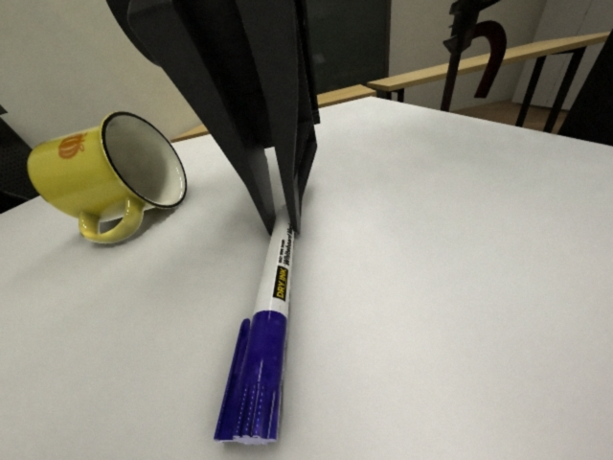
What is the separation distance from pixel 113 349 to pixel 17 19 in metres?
1.24

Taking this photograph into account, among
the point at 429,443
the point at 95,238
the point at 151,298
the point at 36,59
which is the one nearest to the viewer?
the point at 429,443

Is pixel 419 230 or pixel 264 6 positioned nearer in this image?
pixel 264 6

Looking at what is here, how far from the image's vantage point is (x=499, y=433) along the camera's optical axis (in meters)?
0.06

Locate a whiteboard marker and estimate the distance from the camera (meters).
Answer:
(280, 245), 0.118 meters

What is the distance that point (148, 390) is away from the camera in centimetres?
8.5

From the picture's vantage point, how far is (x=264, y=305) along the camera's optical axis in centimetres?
8.7

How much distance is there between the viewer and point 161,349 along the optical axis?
0.325 feet

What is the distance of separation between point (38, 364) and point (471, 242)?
0.790 feet

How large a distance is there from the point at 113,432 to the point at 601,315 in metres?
0.19

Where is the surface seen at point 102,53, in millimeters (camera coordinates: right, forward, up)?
(-912, 903, 788)

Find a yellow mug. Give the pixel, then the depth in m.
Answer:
(112, 168), 0.167 m

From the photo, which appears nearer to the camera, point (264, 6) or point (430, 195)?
point (264, 6)

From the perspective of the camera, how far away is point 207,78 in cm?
9.4

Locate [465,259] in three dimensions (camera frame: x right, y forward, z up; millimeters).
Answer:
(83, 106, -15)

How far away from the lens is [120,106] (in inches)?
37.37

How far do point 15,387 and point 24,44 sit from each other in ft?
3.85

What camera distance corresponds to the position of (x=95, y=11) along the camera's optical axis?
901 millimetres

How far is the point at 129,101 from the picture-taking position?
1003mm
